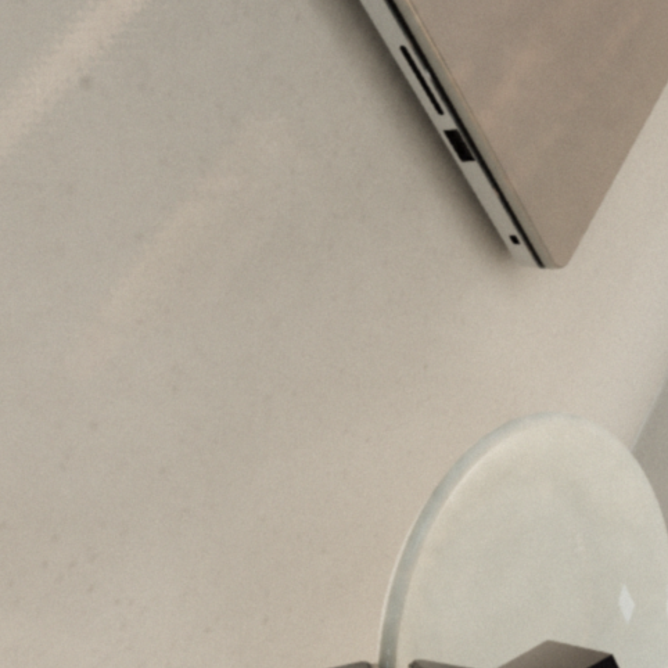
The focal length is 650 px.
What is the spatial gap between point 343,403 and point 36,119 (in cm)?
11.6

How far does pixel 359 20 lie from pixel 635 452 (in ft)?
0.89

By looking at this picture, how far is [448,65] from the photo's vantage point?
0.612ft

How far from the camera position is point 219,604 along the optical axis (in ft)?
0.63

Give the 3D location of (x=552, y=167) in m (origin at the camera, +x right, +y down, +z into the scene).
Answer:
(0.076, -0.058, 0.225)

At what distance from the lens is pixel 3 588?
152mm

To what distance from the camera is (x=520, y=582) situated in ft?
0.51

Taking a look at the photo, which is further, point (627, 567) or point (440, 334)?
point (440, 334)

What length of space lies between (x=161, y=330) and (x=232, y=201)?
0.127 ft

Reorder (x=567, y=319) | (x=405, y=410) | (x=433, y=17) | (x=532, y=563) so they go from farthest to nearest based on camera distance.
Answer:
(x=567, y=319) > (x=405, y=410) > (x=433, y=17) > (x=532, y=563)

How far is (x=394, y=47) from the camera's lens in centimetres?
19.0

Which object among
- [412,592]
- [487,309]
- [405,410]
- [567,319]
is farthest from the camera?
[567,319]

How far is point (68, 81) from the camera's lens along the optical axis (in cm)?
14.7

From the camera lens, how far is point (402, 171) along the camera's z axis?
21.3cm

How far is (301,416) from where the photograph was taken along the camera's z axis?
20.1 cm

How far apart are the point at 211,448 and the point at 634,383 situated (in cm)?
25.4

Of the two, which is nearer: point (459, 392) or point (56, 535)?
point (56, 535)

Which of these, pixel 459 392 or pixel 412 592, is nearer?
pixel 412 592

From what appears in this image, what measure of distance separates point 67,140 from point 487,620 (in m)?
0.14

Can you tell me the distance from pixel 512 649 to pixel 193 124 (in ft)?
0.49

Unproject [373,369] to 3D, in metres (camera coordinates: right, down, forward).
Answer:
(0.013, 0.012, 0.218)

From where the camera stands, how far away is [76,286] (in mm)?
154

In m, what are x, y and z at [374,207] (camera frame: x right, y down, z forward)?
(0.013, -0.040, 0.208)
